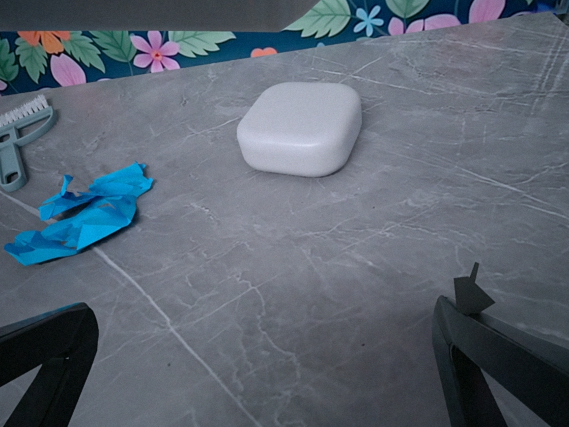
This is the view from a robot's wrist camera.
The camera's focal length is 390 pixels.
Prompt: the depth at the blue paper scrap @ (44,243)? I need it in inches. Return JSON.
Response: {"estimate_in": 10.5}

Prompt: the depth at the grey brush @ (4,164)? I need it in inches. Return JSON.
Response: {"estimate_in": 14.2}

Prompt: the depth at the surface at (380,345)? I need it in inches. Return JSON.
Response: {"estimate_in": 7.3}

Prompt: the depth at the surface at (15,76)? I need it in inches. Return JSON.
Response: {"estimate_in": 20.0}

